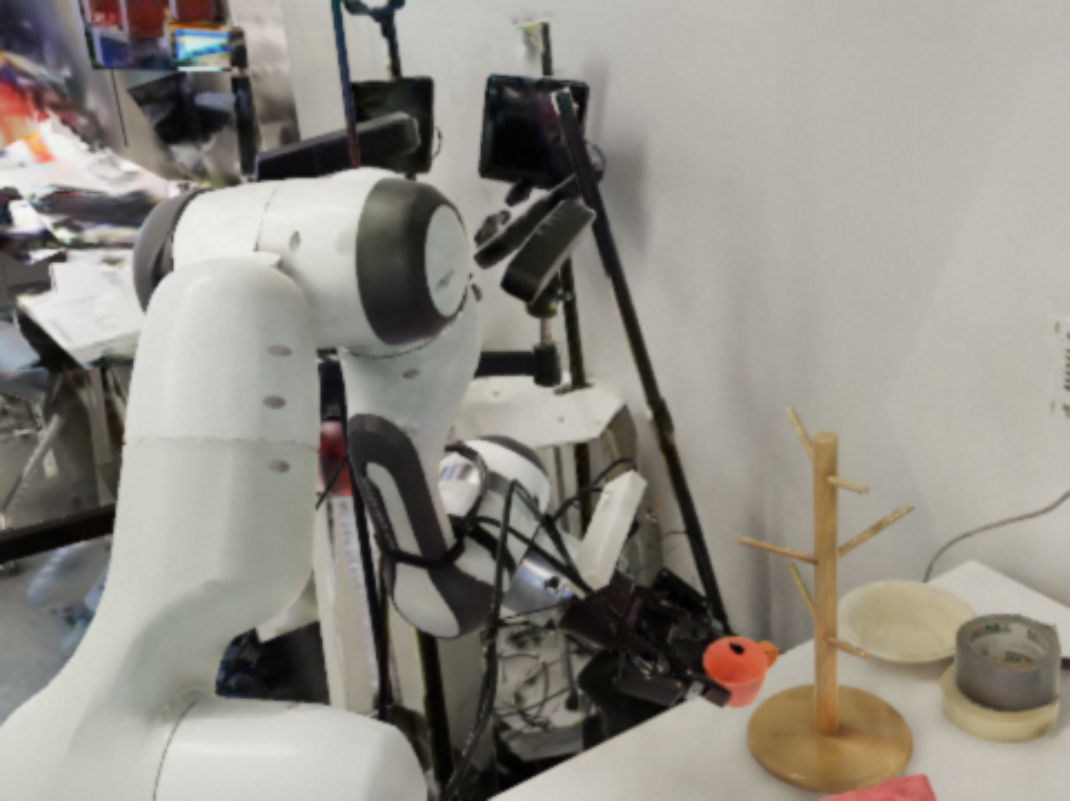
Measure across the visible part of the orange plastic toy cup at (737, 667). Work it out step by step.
Physical span ≈ 6.2 cm
Edges: (705, 650), (762, 681)
Span in pixels = √((762 − 705)² + (681 − 650)²) = 65 px
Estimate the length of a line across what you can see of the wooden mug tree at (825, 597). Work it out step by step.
Physical span ≈ 36.2 cm
Edges: (825, 432), (825, 794)
Span in pixels = 794 − 432 = 362 px
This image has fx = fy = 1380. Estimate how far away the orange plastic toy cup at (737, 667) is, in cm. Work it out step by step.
Distance = focal length × physical span ÷ span in pixels = 1380 × 6.2 ÷ 65 = 131.6 cm
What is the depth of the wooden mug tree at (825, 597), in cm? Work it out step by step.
Distance = focal length × physical span ÷ span in pixels = 1380 × 36.2 ÷ 362 = 138.0 cm
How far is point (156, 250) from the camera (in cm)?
85.3
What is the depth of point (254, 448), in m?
0.748
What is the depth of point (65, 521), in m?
1.211
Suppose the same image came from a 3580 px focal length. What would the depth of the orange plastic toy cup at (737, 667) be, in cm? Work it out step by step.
Distance = focal length × physical span ÷ span in pixels = 3580 × 6.2 ÷ 65 = 341.5 cm
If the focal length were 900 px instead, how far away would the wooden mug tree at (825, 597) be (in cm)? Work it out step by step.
Distance = focal length × physical span ÷ span in pixels = 900 × 36.2 ÷ 362 = 90.0 cm
